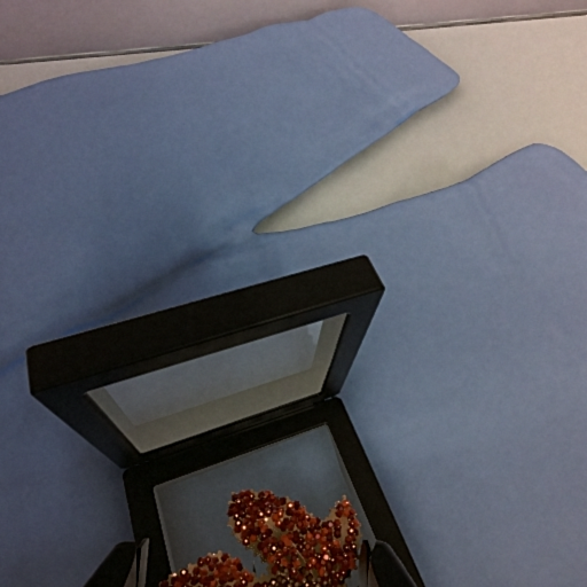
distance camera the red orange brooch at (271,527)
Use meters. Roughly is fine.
0.09 meters
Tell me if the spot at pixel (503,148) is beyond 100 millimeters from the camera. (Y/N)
Y
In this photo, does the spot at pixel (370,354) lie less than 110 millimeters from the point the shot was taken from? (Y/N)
N
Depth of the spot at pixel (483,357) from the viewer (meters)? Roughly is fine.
0.17 meters
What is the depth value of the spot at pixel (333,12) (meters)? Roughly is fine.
0.28 meters
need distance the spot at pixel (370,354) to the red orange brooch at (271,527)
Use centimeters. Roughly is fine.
8 centimeters
